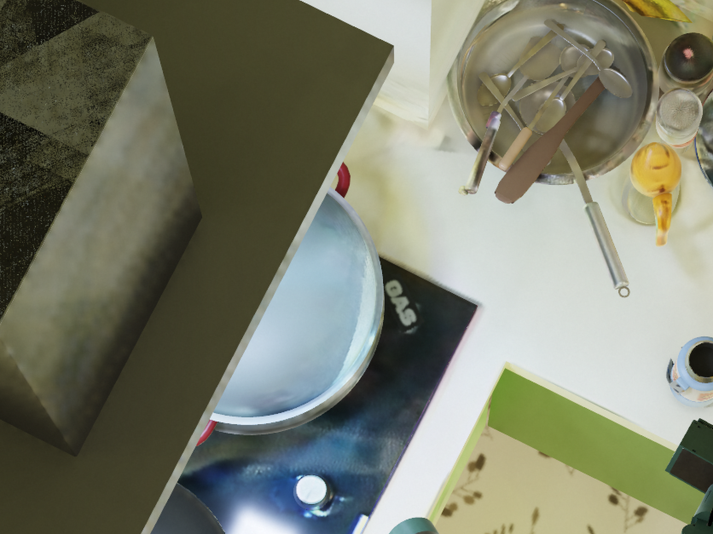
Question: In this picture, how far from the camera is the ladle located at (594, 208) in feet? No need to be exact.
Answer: Along the camera's viewing axis, the ladle located at (594, 208) is 15 ft out.

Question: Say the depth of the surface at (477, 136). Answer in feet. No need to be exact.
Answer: The depth of the surface at (477, 136) is 15 ft.

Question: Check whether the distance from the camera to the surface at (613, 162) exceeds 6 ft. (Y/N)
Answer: Y

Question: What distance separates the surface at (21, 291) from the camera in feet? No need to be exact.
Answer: Along the camera's viewing axis, the surface at (21, 291) is 9 ft out.

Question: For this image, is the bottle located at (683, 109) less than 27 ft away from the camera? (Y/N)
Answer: Y

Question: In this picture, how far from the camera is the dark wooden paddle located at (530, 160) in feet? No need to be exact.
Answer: The depth of the dark wooden paddle located at (530, 160) is 15 ft.

